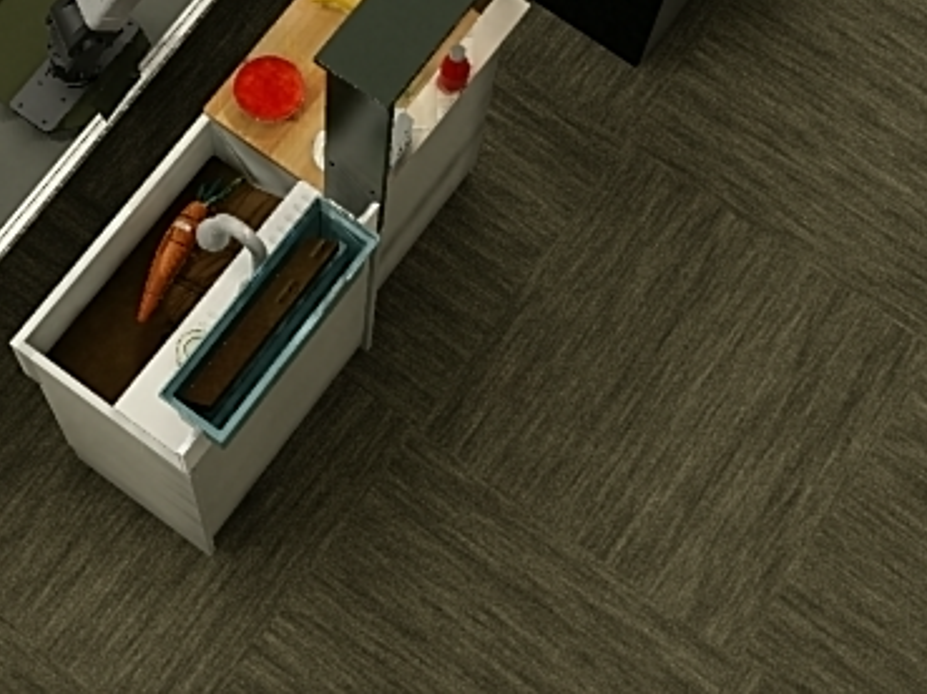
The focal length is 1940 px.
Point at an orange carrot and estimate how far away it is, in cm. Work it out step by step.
Location: (164, 260)
Endpoints: (143, 295), (224, 176)
Apparent size = sqrt((224 - 143)^2 + (295 - 176)^2) = 144 px
Physical size ≈ 20.7 cm
Distance = focal length * physical size / apparent size = 1940 * 20.7 / 144 = 278.9 cm
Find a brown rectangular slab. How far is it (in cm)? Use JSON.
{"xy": [249, 340], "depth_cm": 232.8}
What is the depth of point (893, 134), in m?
3.26
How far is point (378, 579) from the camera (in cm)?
294.1
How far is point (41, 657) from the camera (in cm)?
287.4
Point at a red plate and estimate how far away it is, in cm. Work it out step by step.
Location: (267, 86)
Endpoints: (233, 88), (306, 88)
Apparent size = 306 - 233 = 73 px
Physical size ≈ 9.8 cm
Distance = focal length * physical size / apparent size = 1940 * 9.8 / 73 = 260.4 cm
